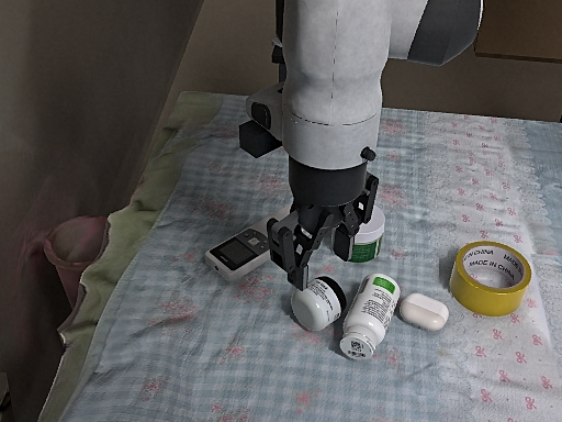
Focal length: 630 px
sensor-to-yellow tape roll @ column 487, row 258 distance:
808 millimeters
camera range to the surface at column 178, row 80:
2264 millimeters
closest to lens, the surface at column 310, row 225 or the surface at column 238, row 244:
the surface at column 310, row 225
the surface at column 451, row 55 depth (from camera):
578 millimeters
